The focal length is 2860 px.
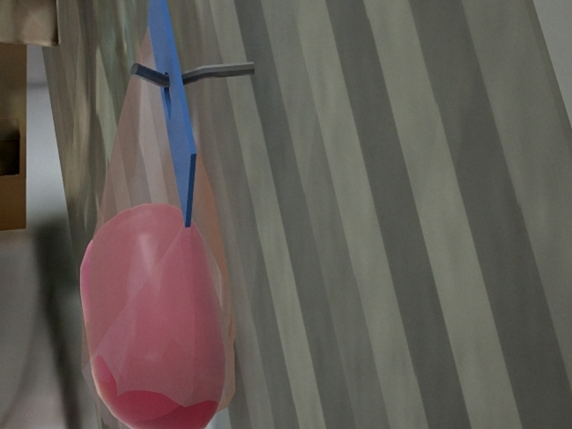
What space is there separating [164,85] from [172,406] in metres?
0.148

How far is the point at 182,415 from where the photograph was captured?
3.681 ft

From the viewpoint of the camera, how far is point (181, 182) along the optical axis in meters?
1.027

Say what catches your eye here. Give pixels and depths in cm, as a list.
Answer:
- red rounded toy [183, 312]: 107.1 cm

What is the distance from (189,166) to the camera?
1.002 metres

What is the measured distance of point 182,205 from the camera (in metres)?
1.028

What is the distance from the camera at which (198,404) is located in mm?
1121

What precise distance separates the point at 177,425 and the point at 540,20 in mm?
506

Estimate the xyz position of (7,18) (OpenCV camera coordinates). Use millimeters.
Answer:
(-150, -106, 1540)

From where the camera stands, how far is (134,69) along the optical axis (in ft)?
3.370

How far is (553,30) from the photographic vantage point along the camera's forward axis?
635 millimetres

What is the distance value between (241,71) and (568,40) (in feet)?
1.377

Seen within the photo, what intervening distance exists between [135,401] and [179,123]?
149 mm

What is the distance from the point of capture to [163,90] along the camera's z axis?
1.053 meters

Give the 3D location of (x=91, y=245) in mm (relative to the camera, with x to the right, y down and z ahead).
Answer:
(-79, 12, 1154)
